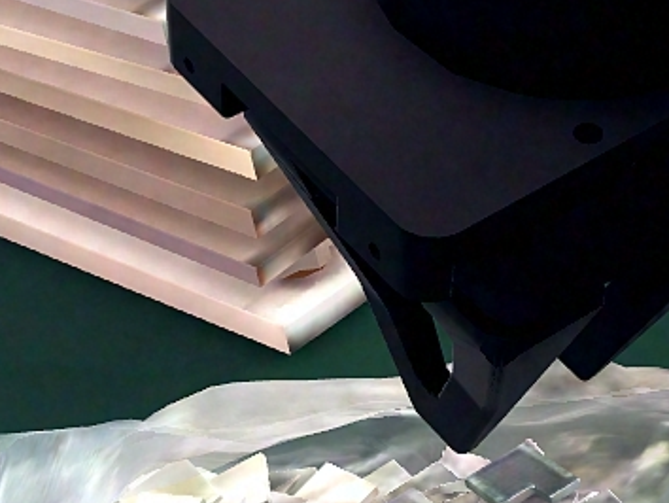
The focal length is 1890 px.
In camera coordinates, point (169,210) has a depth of 22.5 in.
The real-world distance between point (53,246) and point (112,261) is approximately 1.3 in.
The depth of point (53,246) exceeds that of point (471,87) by 13.7 in.
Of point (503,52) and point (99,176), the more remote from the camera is point (99,176).
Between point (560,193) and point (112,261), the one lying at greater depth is point (112,261).
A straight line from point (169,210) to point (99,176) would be 1.0 in long.
